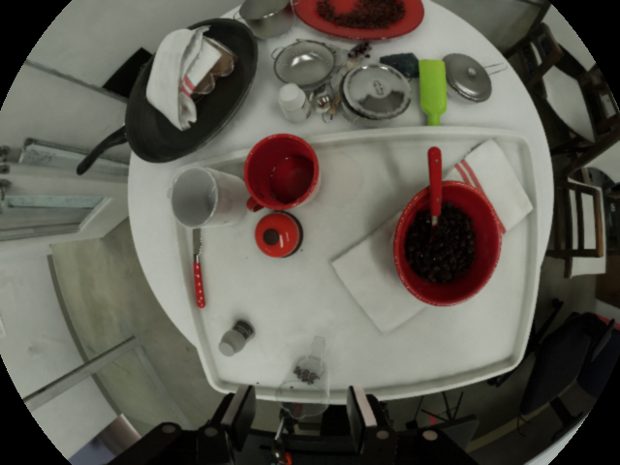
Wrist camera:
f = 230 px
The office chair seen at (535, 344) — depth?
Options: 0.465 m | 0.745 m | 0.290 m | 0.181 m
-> 0.745 m
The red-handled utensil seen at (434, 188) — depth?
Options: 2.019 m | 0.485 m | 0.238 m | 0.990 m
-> 0.238 m
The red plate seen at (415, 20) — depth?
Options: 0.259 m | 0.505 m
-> 0.259 m
